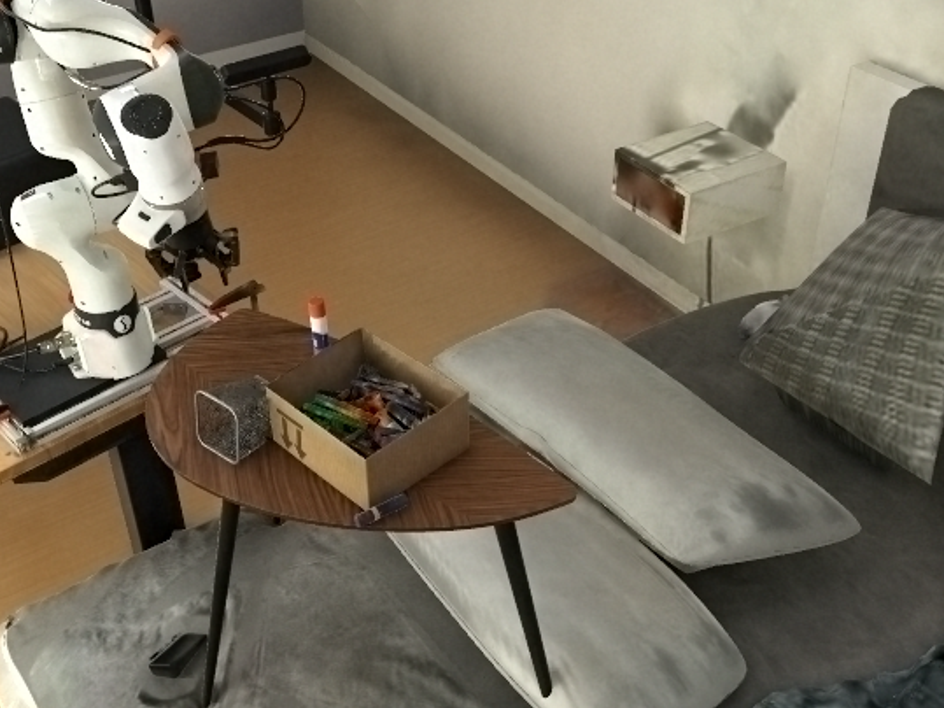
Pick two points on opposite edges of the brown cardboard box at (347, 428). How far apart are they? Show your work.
Physical size ≈ 24.1 cm
Opposite edges: (299, 460), (436, 371)
Size in pixels = √((436 − 299)² + (460 − 371)²) = 163 px
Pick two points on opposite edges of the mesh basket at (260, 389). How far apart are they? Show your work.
Physical size ≈ 12.7 cm
Opposite edges: (229, 382), (237, 464)
Size in pixels = √((237 − 229)² + (464 − 382)²) = 82 px
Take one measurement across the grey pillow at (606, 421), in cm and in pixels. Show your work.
Physical size ≈ 70.2 cm
Opposite edges: (484, 331), (784, 553)
Size in pixels = √((784 − 484)² + (553 − 331)²) = 373 px
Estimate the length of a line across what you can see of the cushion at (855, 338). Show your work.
Physical size ≈ 47.7 cm
Opposite edges: (826, 434), (895, 210)
Size in pixels = √((895 − 826)² + (434 − 210)²) = 234 px
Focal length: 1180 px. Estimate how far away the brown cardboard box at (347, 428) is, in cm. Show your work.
Depth = focal length × physical size ÷ size in pixels = 1180 × 24.1 ÷ 163 = 174.5 cm
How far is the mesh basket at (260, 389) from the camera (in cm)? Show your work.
Depth = focal length × physical size ÷ size in pixels = 1180 × 12.7 ÷ 82 = 182.8 cm
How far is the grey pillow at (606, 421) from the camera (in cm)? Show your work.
Depth = focal length × physical size ÷ size in pixels = 1180 × 70.2 ÷ 373 = 222.1 cm
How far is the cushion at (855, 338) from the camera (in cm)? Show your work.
Depth = focal length × physical size ÷ size in pixels = 1180 × 47.7 ÷ 234 = 240.5 cm
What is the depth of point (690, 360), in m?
2.753
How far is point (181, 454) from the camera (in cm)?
179.0
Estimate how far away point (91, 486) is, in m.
3.203
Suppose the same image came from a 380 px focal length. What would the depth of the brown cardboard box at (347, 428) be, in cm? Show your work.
Depth = focal length × physical size ÷ size in pixels = 380 × 24.1 ÷ 163 = 56.2 cm
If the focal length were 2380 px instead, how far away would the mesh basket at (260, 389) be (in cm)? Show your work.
Depth = focal length × physical size ÷ size in pixels = 2380 × 12.7 ÷ 82 = 368.6 cm
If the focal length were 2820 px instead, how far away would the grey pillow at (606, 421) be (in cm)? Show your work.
Depth = focal length × physical size ÷ size in pixels = 2820 × 70.2 ÷ 373 = 530.7 cm
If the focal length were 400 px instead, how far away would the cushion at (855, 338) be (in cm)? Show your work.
Depth = focal length × physical size ÷ size in pixels = 400 × 47.7 ÷ 234 = 81.5 cm
